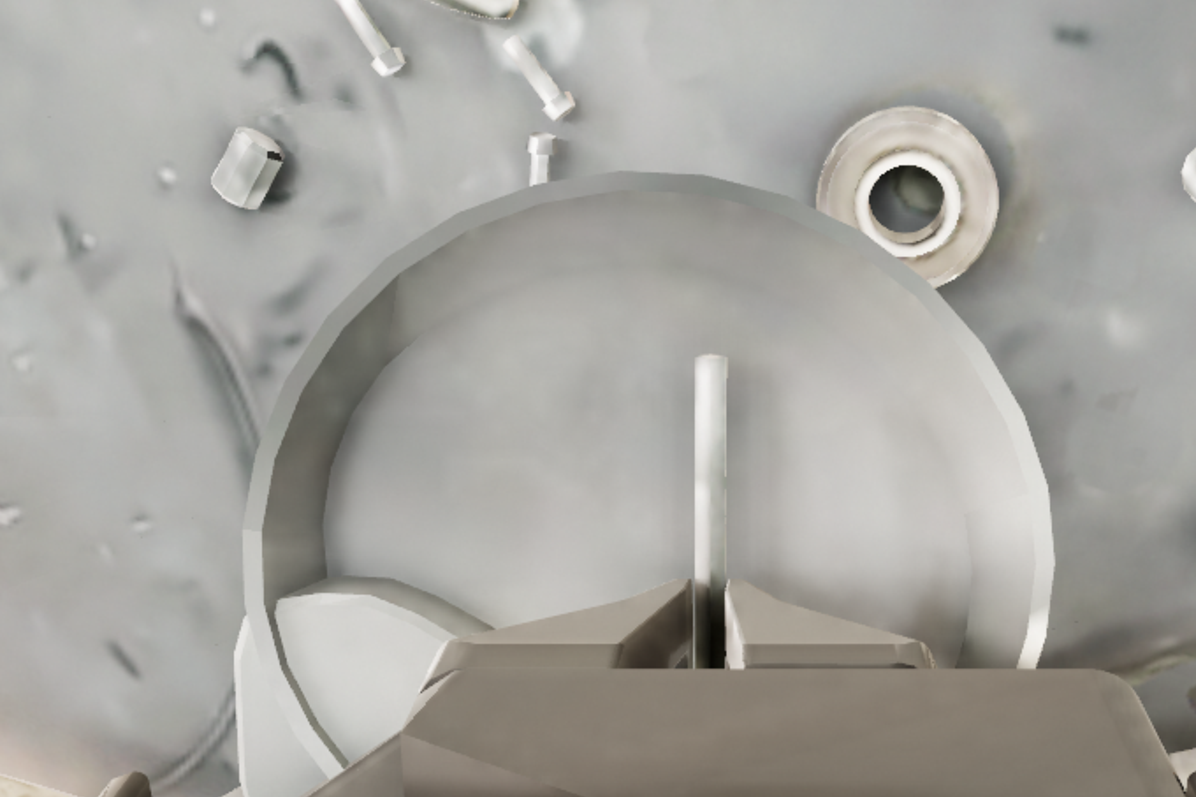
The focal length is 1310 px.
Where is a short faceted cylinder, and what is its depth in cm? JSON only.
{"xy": [236, 169], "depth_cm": 26.1}
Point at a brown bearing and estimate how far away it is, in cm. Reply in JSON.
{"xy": [894, 129], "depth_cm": 24.8}
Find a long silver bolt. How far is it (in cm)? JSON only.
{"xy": [704, 391], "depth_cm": 19.6}
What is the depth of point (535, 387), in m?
0.21
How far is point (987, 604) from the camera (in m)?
0.22
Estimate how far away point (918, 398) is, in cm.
21.1
